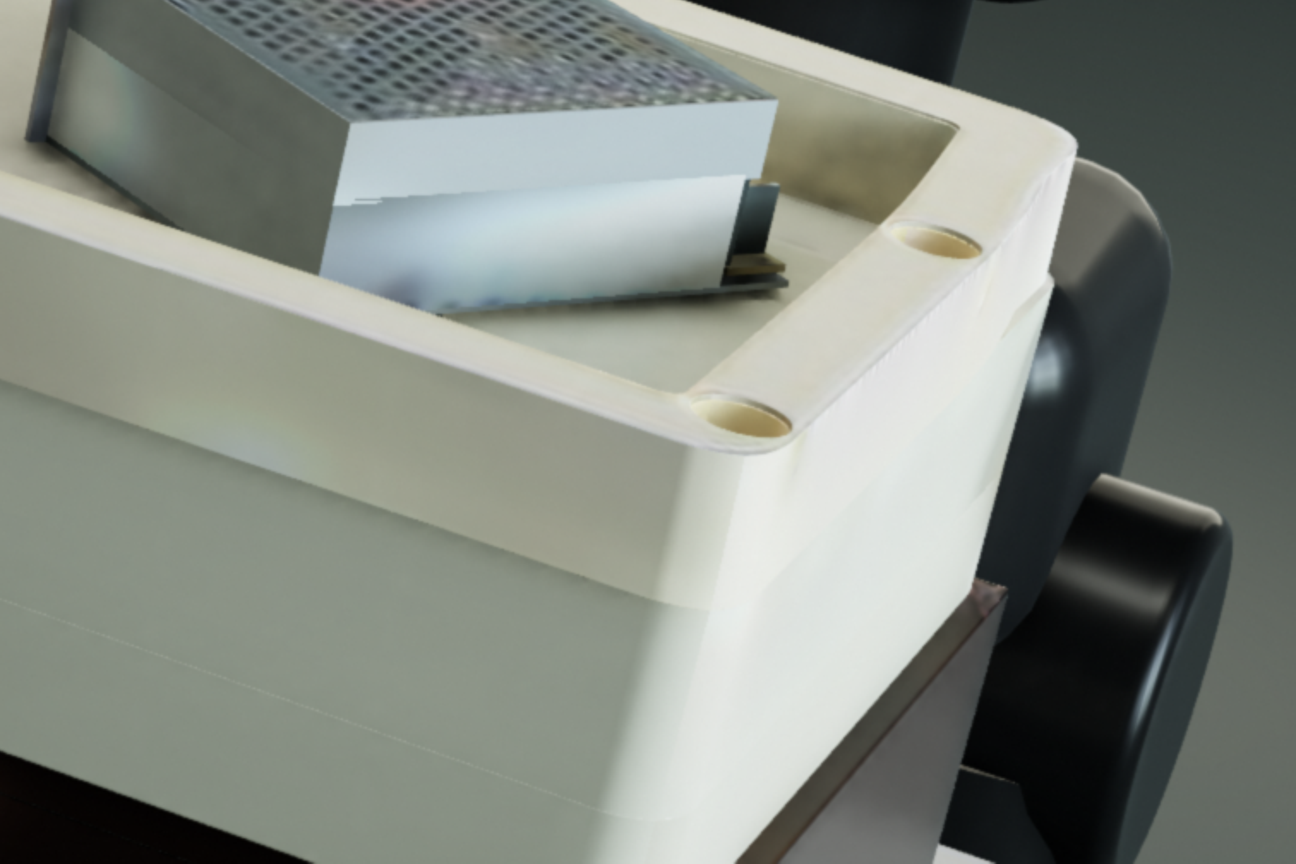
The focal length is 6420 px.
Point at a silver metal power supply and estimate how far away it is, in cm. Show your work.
Location: (540, 96)
Edges: (26, 129), (774, 118)
Span in the image = √((774 − 26)² + (129 − 118)²) = 748 px
True span ≈ 14.7 cm
Depth = focal length × true span / span in the image = 6420 × 14.7 / 748 = 126.2 cm
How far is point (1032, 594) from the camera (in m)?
1.895
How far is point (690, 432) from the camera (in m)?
1.120
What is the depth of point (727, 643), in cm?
113.5
